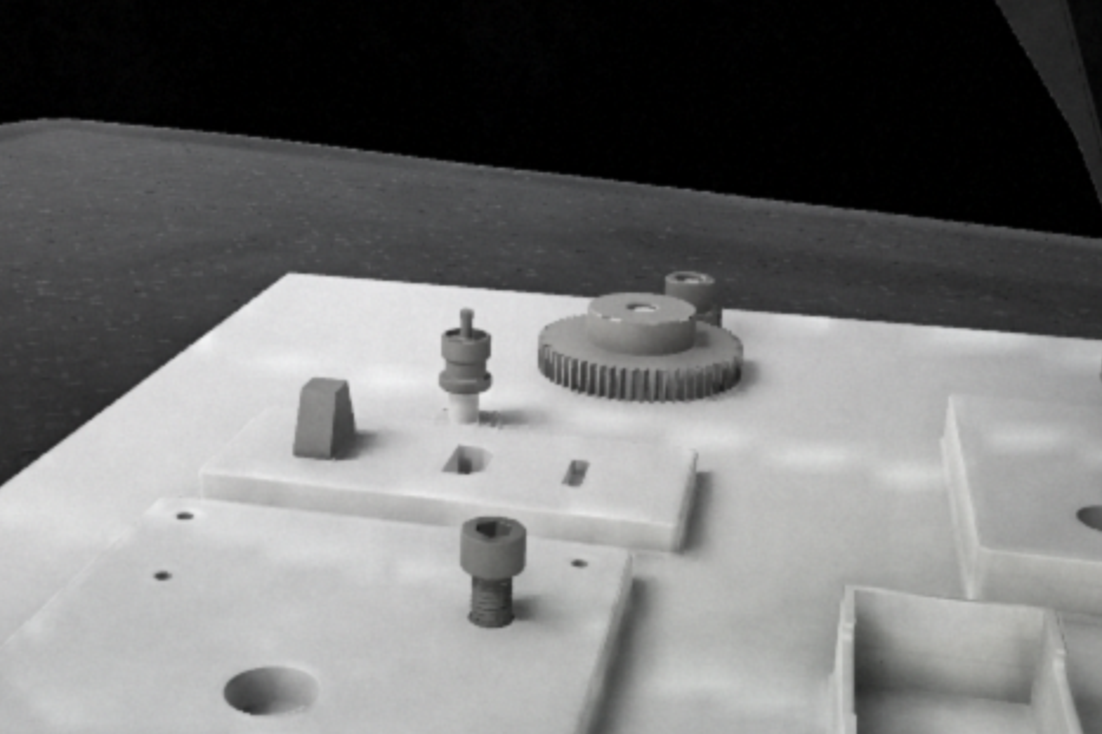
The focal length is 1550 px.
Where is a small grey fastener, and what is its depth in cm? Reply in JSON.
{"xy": [487, 555], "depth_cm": 29.6}
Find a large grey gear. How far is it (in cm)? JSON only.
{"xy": [650, 348], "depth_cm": 46.3}
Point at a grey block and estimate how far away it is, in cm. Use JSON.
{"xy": [336, 414], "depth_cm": 38.5}
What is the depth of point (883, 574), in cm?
34.8
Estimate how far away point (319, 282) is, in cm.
57.3
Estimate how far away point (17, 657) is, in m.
0.288
